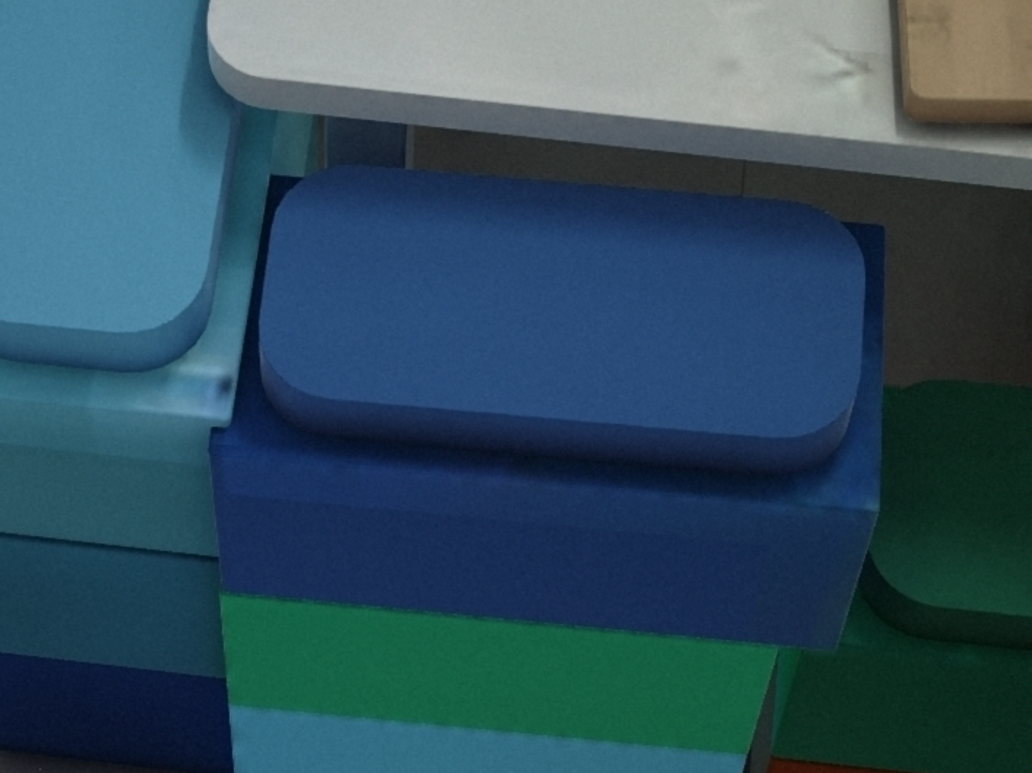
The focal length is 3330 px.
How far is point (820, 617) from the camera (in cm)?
161.8
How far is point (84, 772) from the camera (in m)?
1.942
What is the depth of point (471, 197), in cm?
153.7
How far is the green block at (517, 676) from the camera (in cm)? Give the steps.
Physical size ≈ 28.0 cm
Opposite edges: (223, 644), (761, 704)
Size in pixels = √((761 - 223)² + (704 - 644)²) = 541 px
Depth = focal length · physical size / size in pixels = 3330 · 28.0 / 541 = 172.3 cm
